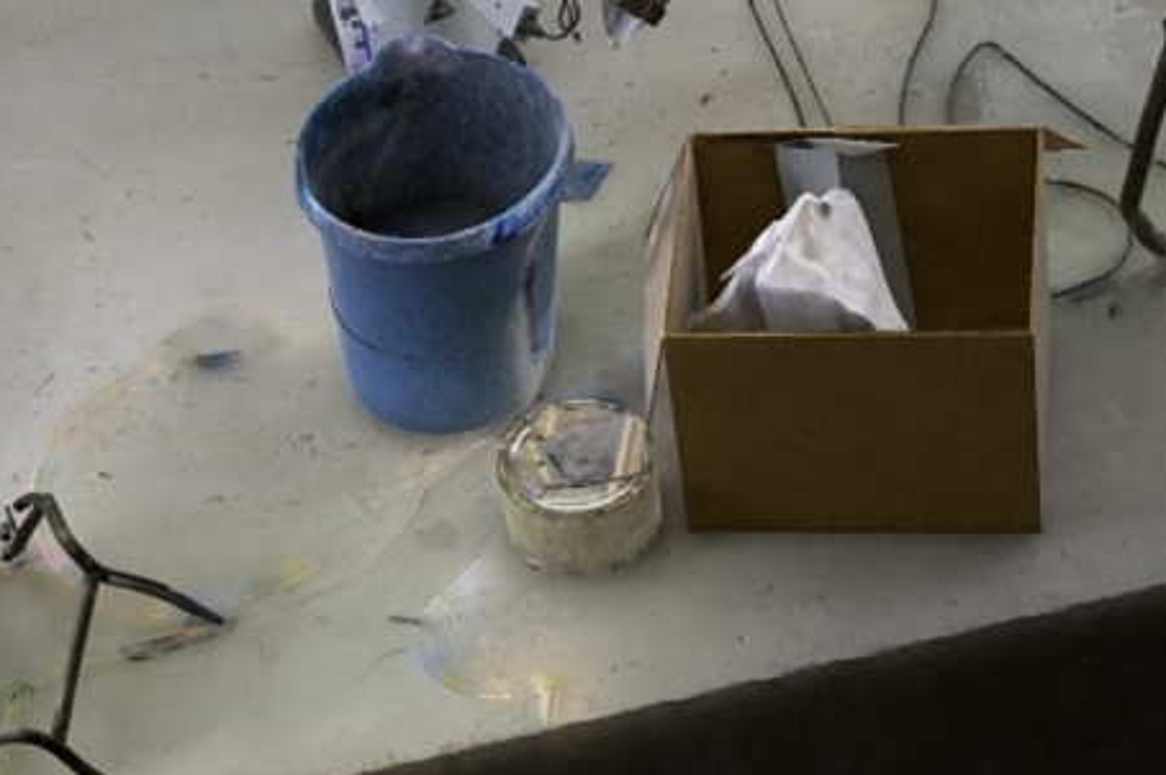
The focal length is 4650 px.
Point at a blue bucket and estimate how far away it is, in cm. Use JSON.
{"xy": [473, 268], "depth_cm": 449.4}
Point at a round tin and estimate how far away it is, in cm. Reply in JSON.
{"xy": [640, 517], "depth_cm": 451.7}
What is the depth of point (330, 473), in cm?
466.5
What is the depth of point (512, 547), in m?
4.572
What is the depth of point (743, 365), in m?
4.369
